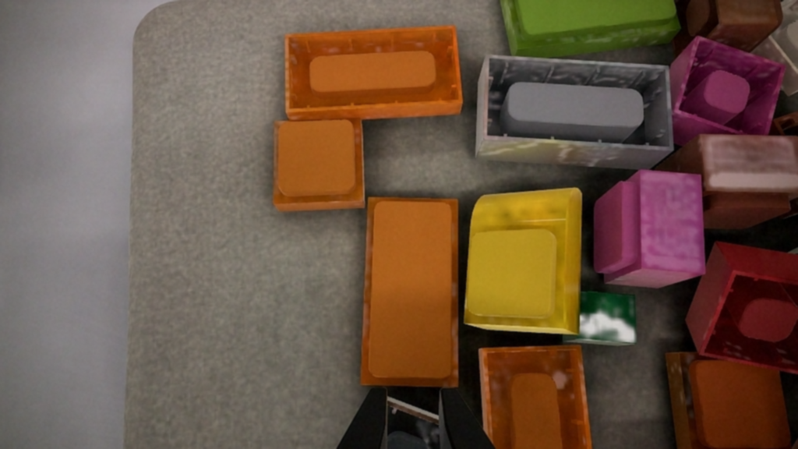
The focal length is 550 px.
The orange long toy brick @ (x=330, y=81) is the target. How far do I shift sideways and vertically to align?
[1] right: 0.029 m; down: 0.057 m
[2] right: 0.029 m; up: 0.057 m
[3] left: 0.029 m; up: 0.057 m
[4] left: 0.029 m; down: 0.057 m
[3] left: 0.029 m; up: 0.057 m
Determine the axial distance between the fingertips and the pink toy brick @ (x=668, y=221).
[1] 0.067 m
[2] 0.047 m
[2] 0.047 m
From the fingertips, how would one move along the gripper's axes to arrive at the orange square toy block @ (x=316, y=181)?
[1] left: 0.032 m; down: 0.030 m; forward: 0.072 m
[2] left: 0.032 m; up: 0.030 m; forward: 0.072 m
[3] right: 0.032 m; down: 0.030 m; forward: 0.072 m
[4] right: 0.032 m; up: 0.030 m; forward: 0.072 m
[2] left: 0.032 m; up: 0.030 m; forward: 0.072 m
